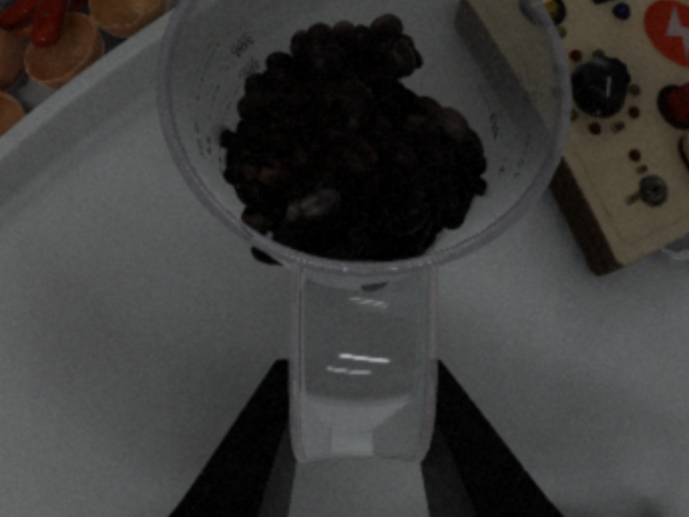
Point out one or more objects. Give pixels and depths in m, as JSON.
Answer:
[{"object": "clear jug", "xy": [380, 391], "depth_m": 0.104}]

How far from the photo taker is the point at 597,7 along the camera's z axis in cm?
25.4

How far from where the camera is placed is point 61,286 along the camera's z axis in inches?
10.89

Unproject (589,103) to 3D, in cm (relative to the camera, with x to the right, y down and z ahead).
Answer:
(10.8, -7.0, 23.9)

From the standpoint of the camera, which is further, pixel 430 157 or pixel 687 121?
pixel 687 121

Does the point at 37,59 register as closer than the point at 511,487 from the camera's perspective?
No

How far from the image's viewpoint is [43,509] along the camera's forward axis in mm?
257

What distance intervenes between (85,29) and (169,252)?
139 mm

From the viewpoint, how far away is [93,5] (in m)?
0.28

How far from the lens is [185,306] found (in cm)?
27.1

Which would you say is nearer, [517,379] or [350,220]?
[350,220]

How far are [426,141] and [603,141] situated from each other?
12.6 centimetres

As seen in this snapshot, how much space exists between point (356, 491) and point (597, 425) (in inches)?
4.64

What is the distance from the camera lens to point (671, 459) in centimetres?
24.5

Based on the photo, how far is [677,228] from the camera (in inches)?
9.11

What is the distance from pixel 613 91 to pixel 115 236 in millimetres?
243

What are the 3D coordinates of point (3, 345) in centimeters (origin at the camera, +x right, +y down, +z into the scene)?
(-18.2, 4.2, 27.3)

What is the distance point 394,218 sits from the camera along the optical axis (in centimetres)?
14.3
